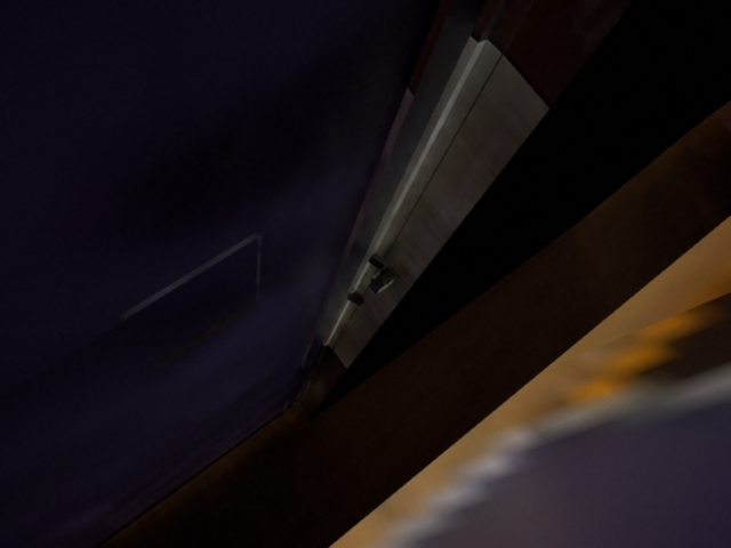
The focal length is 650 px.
The camera sees the spot at (717, 115) at a depth of 201.4 cm.
The camera sees the spot at (111, 156) at a depth of 18.5 cm.
The camera sees the spot at (161, 521) at a depth of 140.8 cm.
The camera sees the spot at (218, 488) at a depth of 144.7 cm.
The camera sees the spot at (168, 407) at a depth of 55.5 cm.
The camera sees the spot at (449, 159) at a depth of 38.6 cm.
